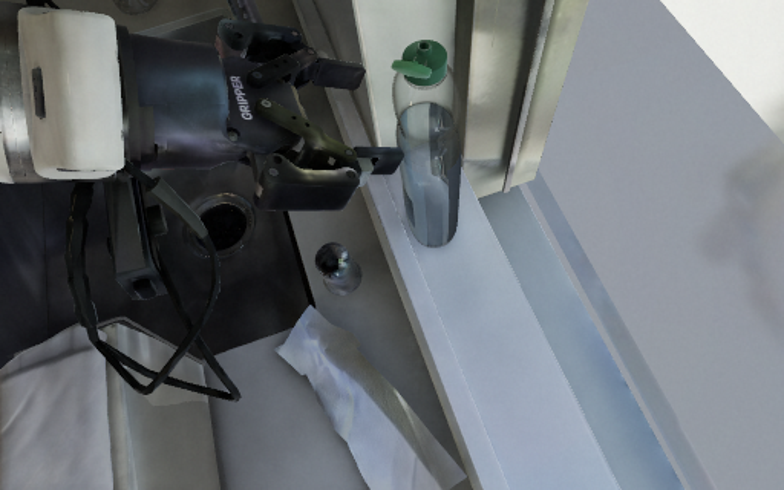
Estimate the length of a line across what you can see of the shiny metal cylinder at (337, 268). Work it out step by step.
True span: about 3.7 cm
Endpoints: (323, 278), (351, 259)
Span in pixels = sqrt((351 - 323)^2 + (278 - 259)^2) = 34 px
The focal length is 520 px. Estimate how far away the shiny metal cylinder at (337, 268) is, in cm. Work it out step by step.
Depth = focal length * true span / span in pixels = 520 * 3.7 / 34 = 56.6 cm
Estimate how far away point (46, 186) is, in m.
0.913
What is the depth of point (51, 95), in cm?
21.3
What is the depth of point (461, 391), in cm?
44.9
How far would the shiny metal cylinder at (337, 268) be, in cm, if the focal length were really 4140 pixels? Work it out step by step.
Depth = focal length * true span / span in pixels = 4140 * 3.7 / 34 = 450.5 cm
